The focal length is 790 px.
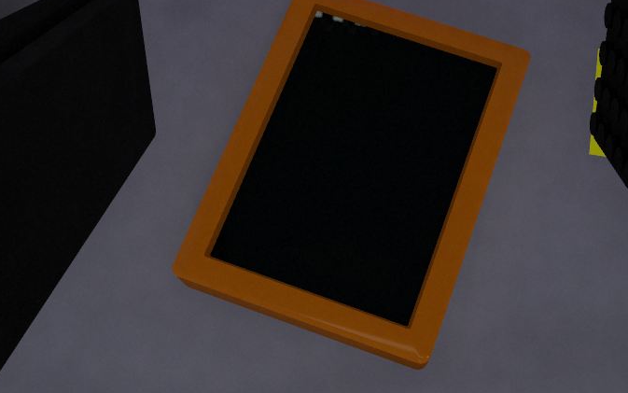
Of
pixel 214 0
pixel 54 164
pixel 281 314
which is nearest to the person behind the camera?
pixel 54 164

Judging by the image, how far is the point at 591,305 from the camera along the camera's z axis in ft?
0.39

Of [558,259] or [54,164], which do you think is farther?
[558,259]

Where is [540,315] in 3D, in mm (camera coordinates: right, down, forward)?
(35, 19, 119)

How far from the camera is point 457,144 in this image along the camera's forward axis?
0.397 feet

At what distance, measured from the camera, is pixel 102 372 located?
0.398 feet

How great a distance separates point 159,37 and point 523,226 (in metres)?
0.07

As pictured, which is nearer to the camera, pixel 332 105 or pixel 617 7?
pixel 617 7

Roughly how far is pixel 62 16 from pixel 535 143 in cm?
7.7

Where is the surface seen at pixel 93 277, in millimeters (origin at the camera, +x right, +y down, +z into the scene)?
(-35, 13, 126)

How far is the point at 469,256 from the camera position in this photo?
0.12m

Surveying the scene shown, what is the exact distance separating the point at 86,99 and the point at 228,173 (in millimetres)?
39

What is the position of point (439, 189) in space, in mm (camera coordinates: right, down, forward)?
(19, -1, 119)

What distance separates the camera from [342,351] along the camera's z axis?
12.0 centimetres

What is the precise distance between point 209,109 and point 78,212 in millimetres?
56

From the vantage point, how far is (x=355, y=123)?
0.405ft

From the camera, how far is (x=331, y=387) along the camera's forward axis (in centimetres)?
11.8

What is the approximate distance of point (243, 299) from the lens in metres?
0.12

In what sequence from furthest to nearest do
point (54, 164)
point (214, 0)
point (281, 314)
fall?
point (214, 0) > point (281, 314) > point (54, 164)

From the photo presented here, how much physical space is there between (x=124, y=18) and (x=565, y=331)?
3.05 inches

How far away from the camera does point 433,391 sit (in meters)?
0.12

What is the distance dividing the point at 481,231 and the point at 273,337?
0.121ft

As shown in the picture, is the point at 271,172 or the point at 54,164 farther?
the point at 271,172
